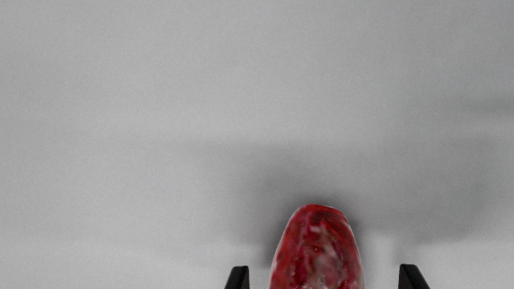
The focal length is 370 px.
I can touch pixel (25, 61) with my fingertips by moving 0.119 m left, 0.088 m up and 0.014 m forward.
